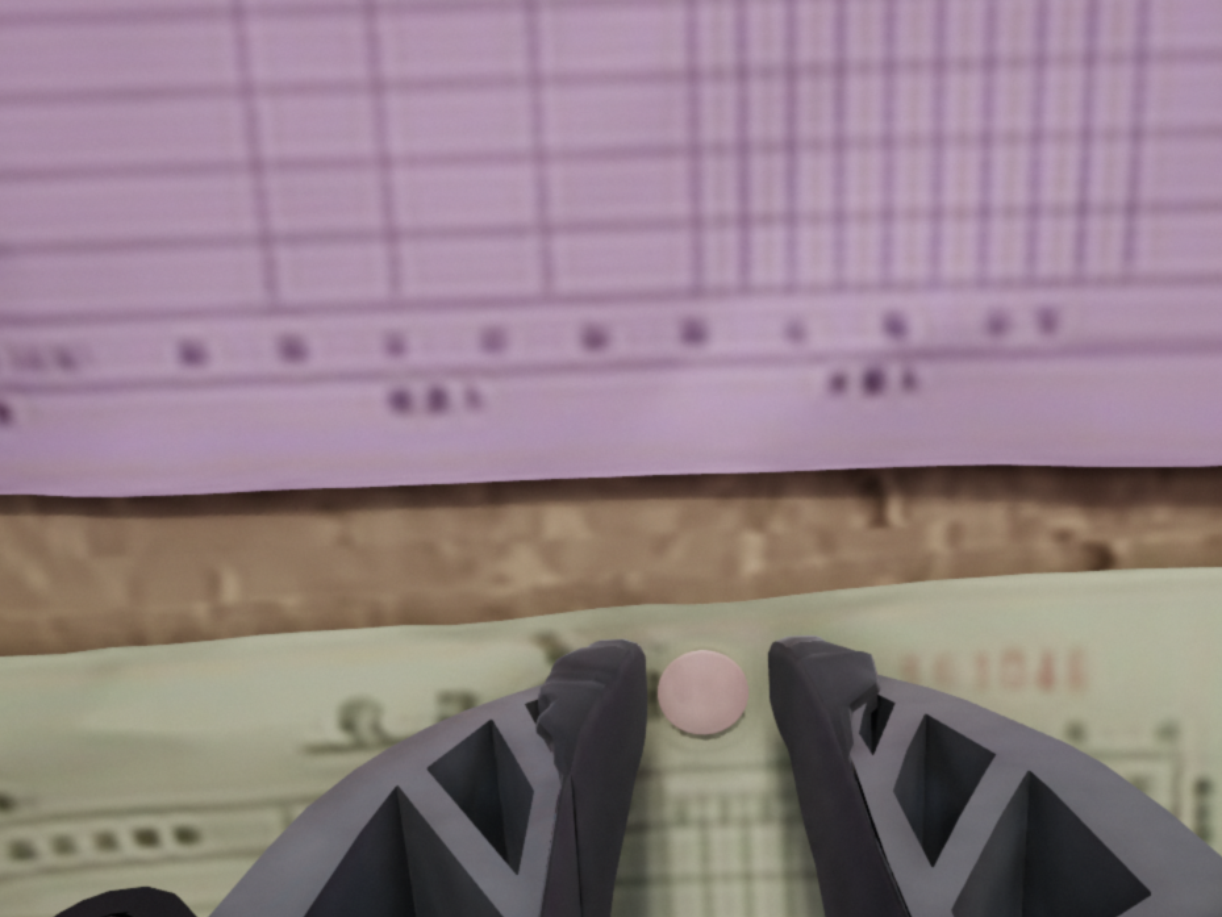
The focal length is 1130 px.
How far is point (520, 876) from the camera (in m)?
0.070
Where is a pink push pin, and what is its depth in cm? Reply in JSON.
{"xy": [687, 700], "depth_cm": 13.1}
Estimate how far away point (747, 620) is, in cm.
13.0
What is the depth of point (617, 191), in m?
0.117
